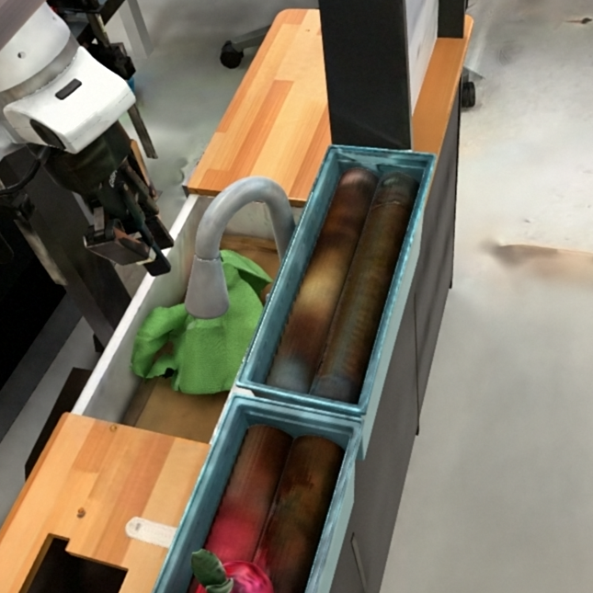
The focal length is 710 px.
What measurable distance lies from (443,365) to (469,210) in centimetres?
41.2

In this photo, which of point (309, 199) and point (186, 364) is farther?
point (186, 364)

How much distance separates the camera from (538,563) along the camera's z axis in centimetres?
111.8

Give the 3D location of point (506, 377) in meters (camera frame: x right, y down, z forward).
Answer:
(0.392, 0.151, 1.326)

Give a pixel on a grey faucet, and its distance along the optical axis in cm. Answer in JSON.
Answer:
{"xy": [204, 279], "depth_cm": 58.6}

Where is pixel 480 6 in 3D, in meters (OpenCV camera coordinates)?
(0.526, -0.828, 2.057)

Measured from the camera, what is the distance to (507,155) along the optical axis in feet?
5.51

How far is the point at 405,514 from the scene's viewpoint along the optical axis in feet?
3.92

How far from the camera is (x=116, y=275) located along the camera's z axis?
121.7cm

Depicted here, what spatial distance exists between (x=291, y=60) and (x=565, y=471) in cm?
80.7

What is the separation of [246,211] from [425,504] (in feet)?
2.01

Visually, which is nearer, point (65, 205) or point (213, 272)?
point (213, 272)

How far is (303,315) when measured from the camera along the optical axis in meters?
0.56

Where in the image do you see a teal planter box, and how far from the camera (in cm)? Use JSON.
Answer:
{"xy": [333, 267], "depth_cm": 59.0}

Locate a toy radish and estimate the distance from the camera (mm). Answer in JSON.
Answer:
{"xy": [241, 590], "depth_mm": 424}

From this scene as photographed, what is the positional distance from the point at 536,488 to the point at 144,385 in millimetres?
716

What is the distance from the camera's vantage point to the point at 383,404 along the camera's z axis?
84.3 centimetres

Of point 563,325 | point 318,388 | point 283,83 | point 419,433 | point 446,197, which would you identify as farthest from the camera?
point 563,325

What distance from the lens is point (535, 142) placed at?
5.557 ft

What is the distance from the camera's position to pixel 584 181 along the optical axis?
1.60 meters
